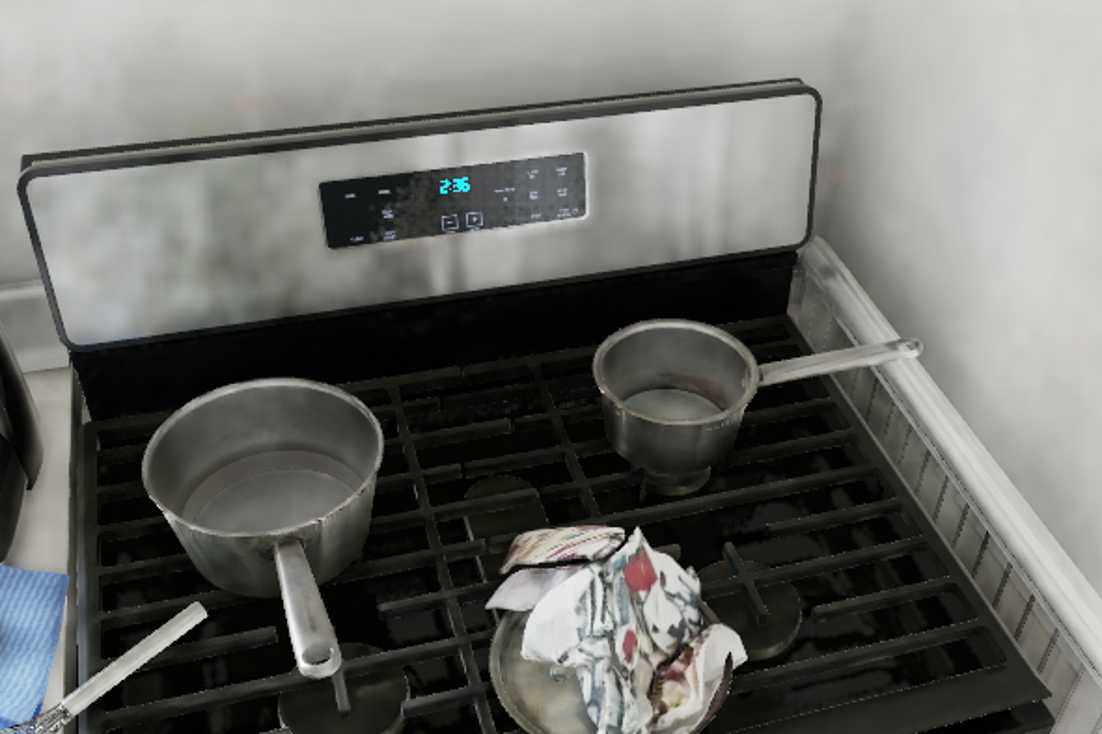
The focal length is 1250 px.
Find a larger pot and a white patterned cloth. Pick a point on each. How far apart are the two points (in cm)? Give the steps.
Larger pot: at (312, 462), depth ≈ 112.9 cm
White patterned cloth: at (584, 608), depth ≈ 94.3 cm
Offset in the image plane ≈ 27.5 cm
Depth offset = 112.9 - 94.3 = 18.6 cm
Distance = √(offset in the image plane² + depth offset²) = √(27.5² + 18.6²) = 33.2 cm
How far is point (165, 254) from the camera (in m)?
1.130
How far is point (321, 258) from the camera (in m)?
1.177
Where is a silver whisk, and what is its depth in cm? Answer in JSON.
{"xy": [137, 658], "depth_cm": 96.7}
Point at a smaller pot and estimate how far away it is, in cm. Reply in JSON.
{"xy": [647, 382], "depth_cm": 126.0}
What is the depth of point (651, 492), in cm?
124.7
